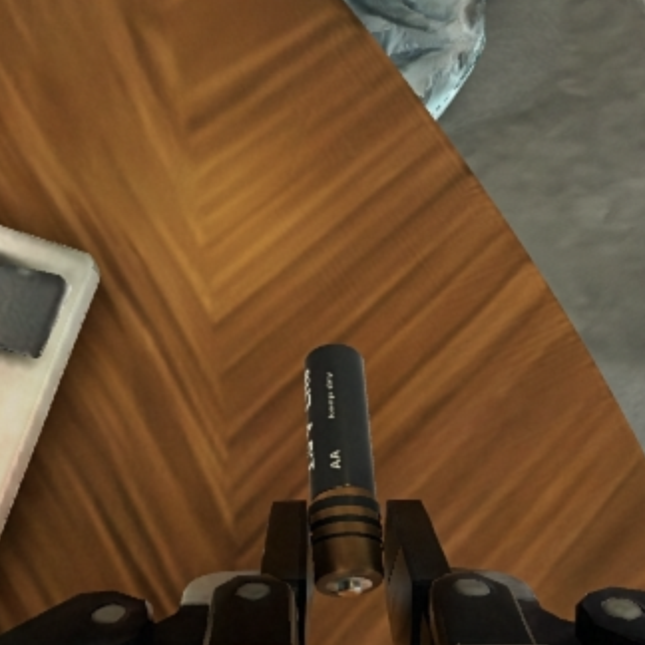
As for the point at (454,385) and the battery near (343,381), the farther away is the point at (454,385).
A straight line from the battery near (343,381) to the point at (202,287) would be 0.087 m long.
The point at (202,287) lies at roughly 0.242 m from the camera.
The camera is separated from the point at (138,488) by 0.219 m.
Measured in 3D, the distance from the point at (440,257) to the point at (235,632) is 0.185 m.
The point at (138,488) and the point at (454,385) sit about 0.101 m from each other.
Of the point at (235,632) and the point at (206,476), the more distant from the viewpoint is the point at (206,476).
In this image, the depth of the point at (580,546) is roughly 0.247 m.
